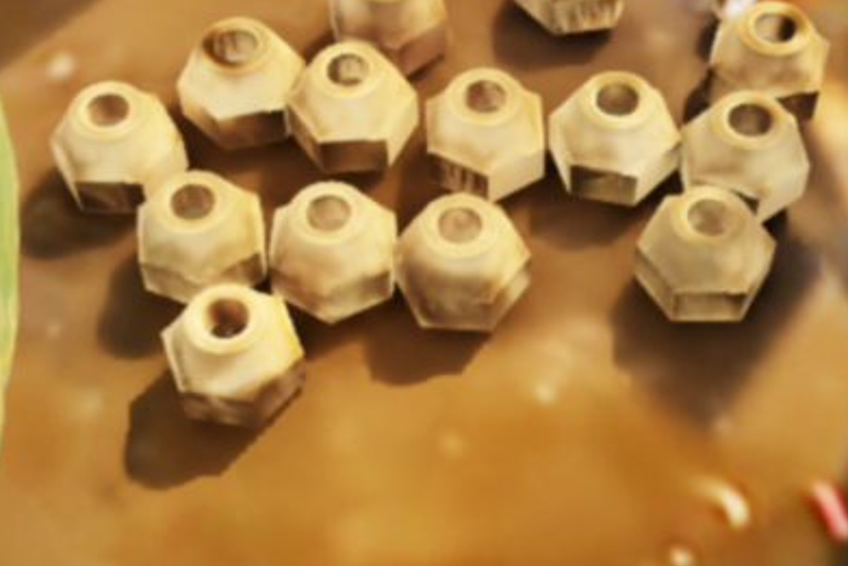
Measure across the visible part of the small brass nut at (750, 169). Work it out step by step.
Real size ~ 2.2 cm
Endpoints: (709, 107), (778, 211)
Size in the image = sqrt((778 - 709)**2 + (211 - 107)**2) = 125 px
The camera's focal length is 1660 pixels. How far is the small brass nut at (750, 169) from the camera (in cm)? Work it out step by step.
Distance from the camera = focal length * real size / size in the image = 1660 * 2.2 / 125 = 29.2 cm
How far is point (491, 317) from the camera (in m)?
0.274
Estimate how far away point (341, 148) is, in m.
0.292
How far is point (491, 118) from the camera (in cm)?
28.4
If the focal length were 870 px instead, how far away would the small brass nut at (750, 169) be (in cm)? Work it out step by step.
Distance from the camera = focal length * real size / size in the image = 870 * 2.2 / 125 = 15.3 cm
